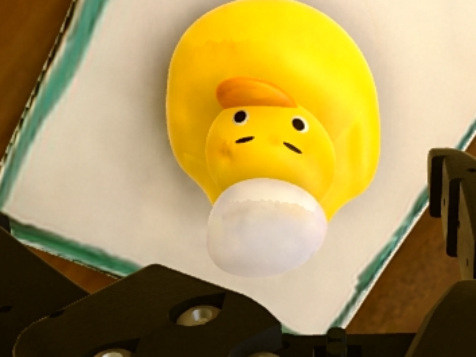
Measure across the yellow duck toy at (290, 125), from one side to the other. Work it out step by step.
True size ≈ 4.9 cm
Edge pixels: (179, 164), (377, 96)
Size in the image = √((377 − 179)² + (164 − 96)²) = 209 px
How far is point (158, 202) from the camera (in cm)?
26.6
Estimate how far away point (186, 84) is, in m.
0.229
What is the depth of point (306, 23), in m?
0.225
